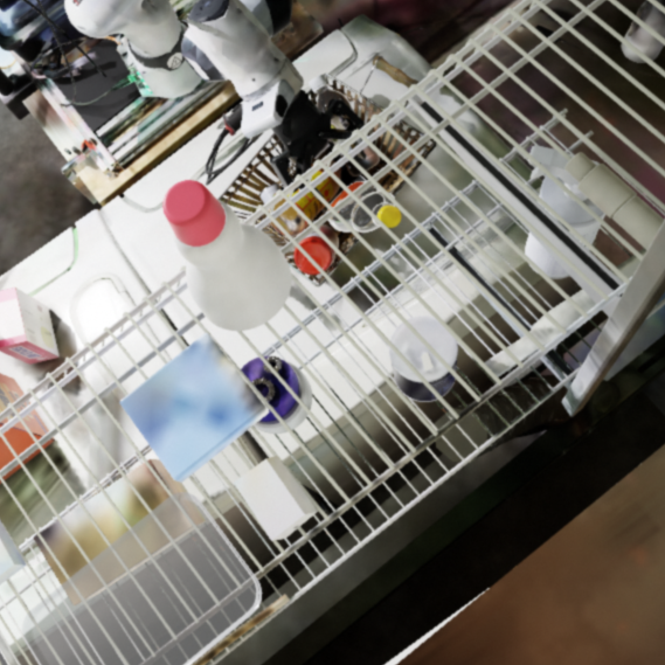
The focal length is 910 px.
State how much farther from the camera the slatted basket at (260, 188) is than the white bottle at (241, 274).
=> It's 85.5 cm farther away.
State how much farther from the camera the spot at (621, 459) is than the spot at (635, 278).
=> It's 159.7 cm farther away.
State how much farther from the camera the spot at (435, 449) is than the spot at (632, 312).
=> It's 160.7 cm farther away.
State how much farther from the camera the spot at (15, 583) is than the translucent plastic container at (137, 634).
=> It's 63.6 cm farther away.
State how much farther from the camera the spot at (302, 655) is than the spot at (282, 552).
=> It's 140.4 cm farther away.
